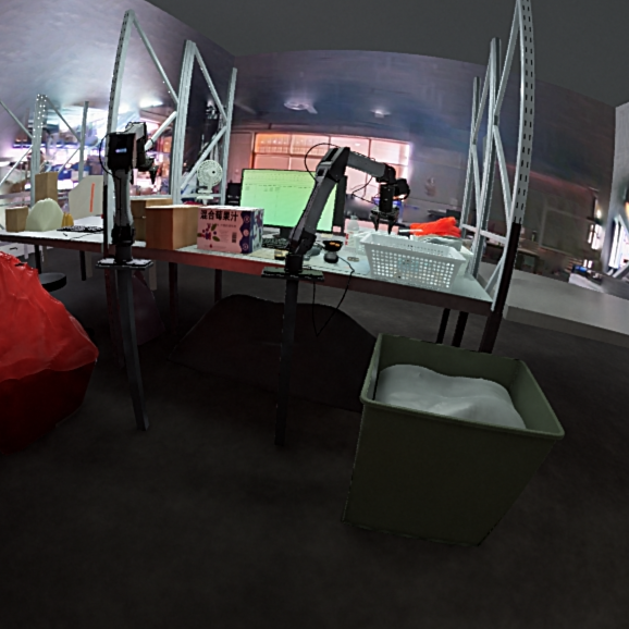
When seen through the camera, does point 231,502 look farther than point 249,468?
No

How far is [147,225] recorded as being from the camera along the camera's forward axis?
4.593 ft

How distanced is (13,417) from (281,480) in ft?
3.638

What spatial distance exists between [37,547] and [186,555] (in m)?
0.521

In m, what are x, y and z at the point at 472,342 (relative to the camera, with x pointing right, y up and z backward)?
(1.379, -0.238, -2.763)

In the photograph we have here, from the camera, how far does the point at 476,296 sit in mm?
1188

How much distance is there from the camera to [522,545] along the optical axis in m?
0.900

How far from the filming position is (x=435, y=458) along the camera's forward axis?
84.5 centimetres

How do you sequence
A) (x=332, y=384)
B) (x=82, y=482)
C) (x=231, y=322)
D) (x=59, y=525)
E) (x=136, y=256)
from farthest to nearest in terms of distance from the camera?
(x=231, y=322) > (x=332, y=384) > (x=136, y=256) > (x=82, y=482) > (x=59, y=525)

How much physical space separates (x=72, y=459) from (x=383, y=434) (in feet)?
3.985

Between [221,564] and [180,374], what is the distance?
46.67 inches

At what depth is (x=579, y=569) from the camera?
0.739 metres

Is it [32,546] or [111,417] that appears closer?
[32,546]

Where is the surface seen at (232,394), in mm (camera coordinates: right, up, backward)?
(-426, -417, -1716)

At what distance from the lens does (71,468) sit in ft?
3.343

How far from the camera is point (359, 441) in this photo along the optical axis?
894 millimetres

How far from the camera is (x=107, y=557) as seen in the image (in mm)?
730
